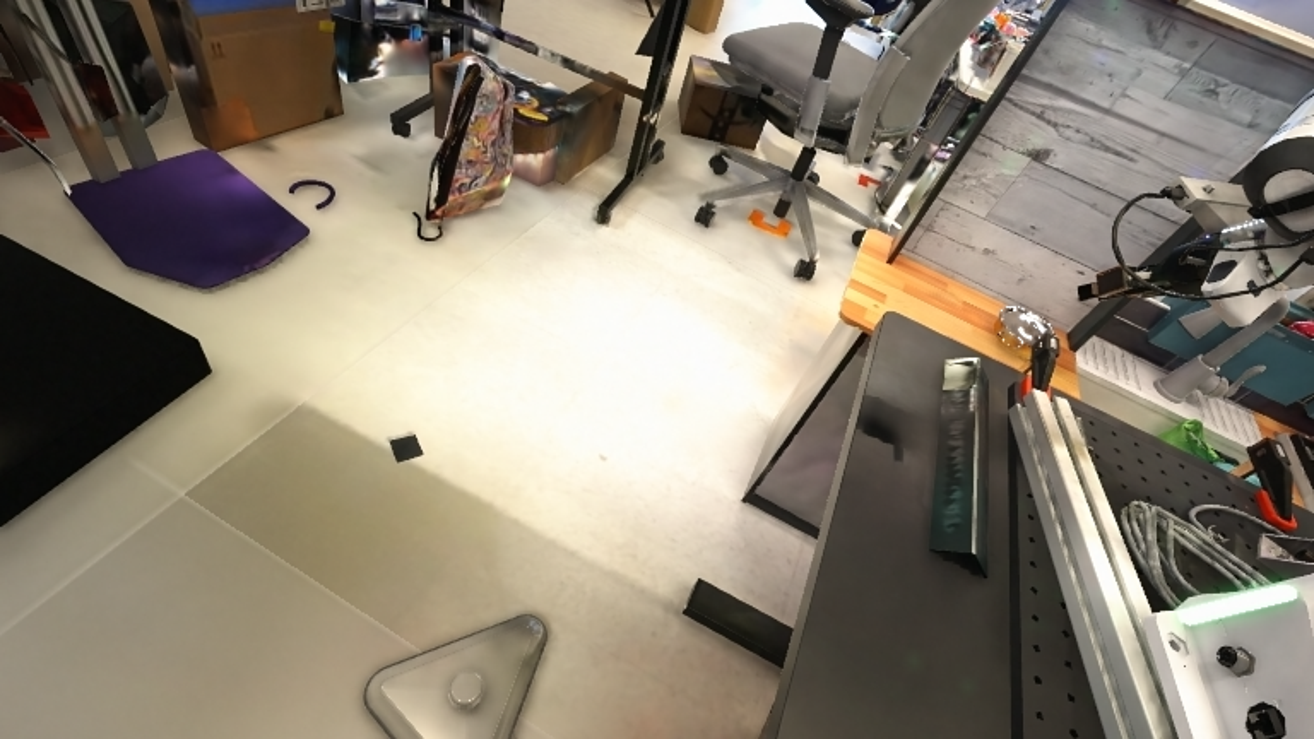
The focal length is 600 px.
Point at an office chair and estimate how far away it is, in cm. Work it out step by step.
Position in the image: (839, 117)
Endpoints: (724, 42), (901, 140)
Apparent span = √((901 - 724)² + (140 - 42)²) = 202 px
Real span ≈ 58.7 cm
Depth = focal length · real span / apparent span = 600 · 58.7 / 202 = 174.4 cm
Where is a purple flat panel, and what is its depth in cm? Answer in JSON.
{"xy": [183, 223], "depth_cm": 144.5}
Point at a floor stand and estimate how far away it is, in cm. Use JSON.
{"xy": [497, 685], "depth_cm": 96.6}
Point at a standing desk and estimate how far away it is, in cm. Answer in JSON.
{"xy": [649, 117], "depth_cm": 181.7}
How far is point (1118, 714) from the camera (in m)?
0.423
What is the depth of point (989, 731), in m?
0.422
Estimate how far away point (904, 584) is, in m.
0.483
